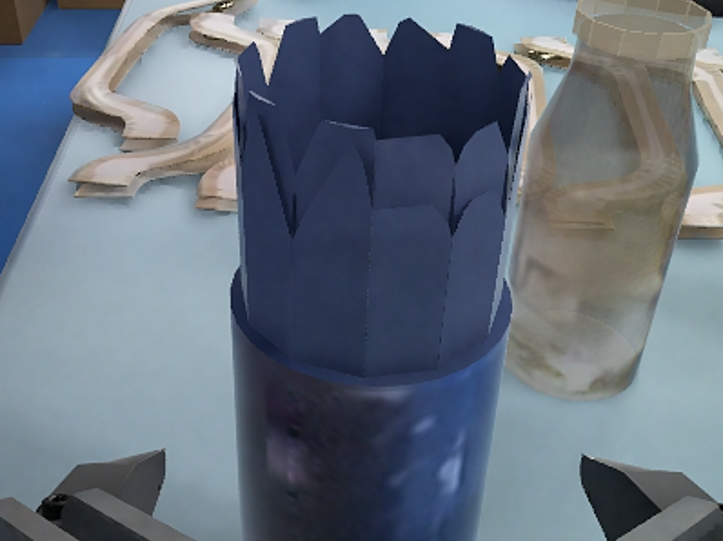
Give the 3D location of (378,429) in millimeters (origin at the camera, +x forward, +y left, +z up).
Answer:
(189, -4, -34)

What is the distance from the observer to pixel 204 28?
698 millimetres

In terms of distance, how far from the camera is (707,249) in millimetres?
487

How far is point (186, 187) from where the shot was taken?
52.2 centimetres

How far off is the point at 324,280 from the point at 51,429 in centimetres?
23.3

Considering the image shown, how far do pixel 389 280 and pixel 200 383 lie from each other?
234 millimetres

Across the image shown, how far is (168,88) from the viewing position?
2.077 feet

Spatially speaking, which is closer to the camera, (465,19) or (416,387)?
(416,387)

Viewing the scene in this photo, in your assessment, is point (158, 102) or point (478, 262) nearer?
point (478, 262)

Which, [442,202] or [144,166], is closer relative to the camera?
[442,202]

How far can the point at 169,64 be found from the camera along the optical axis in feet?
2.19

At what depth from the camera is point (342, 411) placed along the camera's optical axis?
0.612 ft

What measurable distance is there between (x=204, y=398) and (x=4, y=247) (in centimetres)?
151.5

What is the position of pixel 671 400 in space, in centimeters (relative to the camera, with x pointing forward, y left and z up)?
(39.0, -13.3, -5.6)

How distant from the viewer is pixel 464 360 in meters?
0.19

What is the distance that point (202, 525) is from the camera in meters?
0.33

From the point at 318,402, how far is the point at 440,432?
2.8 cm
